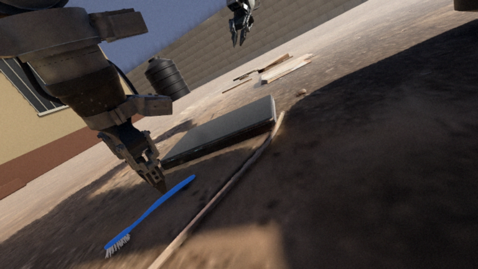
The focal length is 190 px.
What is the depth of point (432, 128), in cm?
20.3
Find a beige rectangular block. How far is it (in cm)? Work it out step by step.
Pixel: (269, 66)
Endpoints: (258, 72), (288, 53)
Span in the image = sqrt((288 - 258)**2 + (72 - 53)**2) = 36 px
True span ~ 28.2 cm
Distance = focal length * true span / span in the image = 190 * 28.2 / 36 = 148.8 cm
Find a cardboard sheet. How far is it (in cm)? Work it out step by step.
Pixel: (297, 66)
Endpoints: (267, 81), (310, 59)
Span in the image = sqrt((310 - 267)**2 + (81 - 59)**2) = 48 px
True span ~ 24.1 cm
Distance = focal length * true span / span in the image = 190 * 24.1 / 48 = 95.4 cm
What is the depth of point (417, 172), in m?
0.17
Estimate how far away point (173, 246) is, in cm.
21.5
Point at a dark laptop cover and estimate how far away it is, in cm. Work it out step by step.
Pixel: (243, 114)
Endpoints: (169, 150), (272, 106)
Span in the image = sqrt((272 - 169)**2 + (150 - 106)**2) = 112 px
True span ~ 30.8 cm
Distance = focal length * true span / span in the image = 190 * 30.8 / 112 = 52.2 cm
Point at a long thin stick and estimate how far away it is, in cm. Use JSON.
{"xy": [209, 207], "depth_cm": 24.9}
